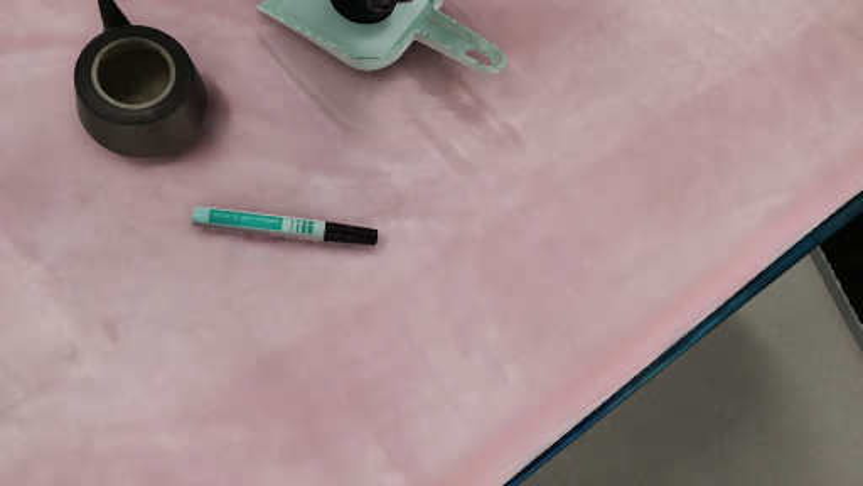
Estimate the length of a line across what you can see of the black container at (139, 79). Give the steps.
Real span ≈ 9.9 cm
Edge pixels: (100, 145), (167, 33)
Span in pixels = √((167 - 100)² + (145 - 33)²) = 131 px
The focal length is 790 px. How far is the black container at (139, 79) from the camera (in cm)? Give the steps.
Distance from the camera = focal length · real span / span in pixels = 790 · 9.9 / 131 = 59.7 cm
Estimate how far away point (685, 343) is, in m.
0.678
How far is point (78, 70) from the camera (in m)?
0.584
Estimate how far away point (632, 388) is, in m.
0.658
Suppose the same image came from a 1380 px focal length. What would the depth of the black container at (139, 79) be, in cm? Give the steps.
Distance from the camera = focal length · real span / span in pixels = 1380 · 9.9 / 131 = 104.3 cm
